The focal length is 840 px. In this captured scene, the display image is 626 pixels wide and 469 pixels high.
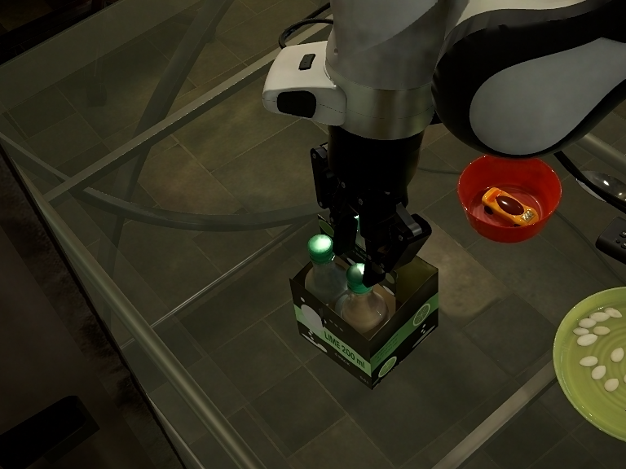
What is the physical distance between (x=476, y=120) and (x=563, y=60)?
0.194 feet

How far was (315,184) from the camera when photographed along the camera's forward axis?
0.76m

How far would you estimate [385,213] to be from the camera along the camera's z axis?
0.69m

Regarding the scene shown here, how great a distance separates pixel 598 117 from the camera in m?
0.49

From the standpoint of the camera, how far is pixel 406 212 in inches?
26.92

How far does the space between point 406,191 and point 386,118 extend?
92mm

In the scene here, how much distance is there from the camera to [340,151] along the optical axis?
656 mm

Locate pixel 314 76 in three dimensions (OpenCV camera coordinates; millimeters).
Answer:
(1, -117, 622)

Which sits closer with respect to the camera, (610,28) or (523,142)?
(610,28)

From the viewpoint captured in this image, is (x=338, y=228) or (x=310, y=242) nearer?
(x=338, y=228)

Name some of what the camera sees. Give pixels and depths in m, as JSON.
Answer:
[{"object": "green plate", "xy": [583, 398], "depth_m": 0.863}]

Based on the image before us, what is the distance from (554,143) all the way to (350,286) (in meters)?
0.33

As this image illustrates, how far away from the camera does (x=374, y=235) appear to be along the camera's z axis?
0.71m

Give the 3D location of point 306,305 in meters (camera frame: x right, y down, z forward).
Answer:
(-0.007, 0.075, 0.883)

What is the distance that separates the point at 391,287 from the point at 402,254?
0.456ft

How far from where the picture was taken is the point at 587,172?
1026 millimetres

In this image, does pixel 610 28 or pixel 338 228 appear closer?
pixel 610 28

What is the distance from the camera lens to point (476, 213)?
3.381ft
